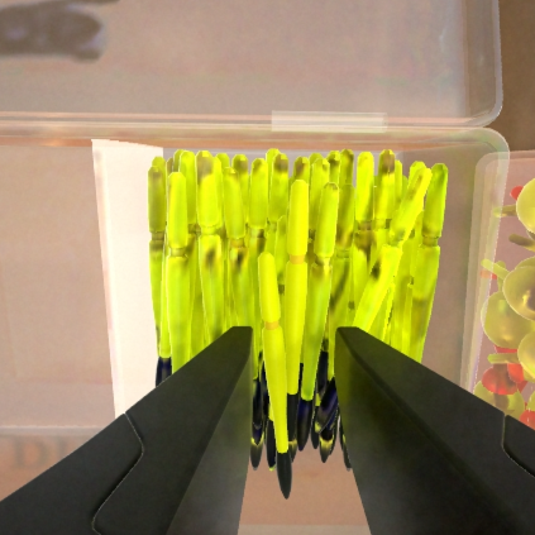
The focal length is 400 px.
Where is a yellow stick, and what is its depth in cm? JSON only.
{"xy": [381, 294], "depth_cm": 7.7}
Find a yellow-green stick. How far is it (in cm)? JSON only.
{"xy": [206, 185], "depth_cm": 7.2}
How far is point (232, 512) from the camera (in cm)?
5.2
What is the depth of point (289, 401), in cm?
8.5
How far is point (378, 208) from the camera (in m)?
0.079
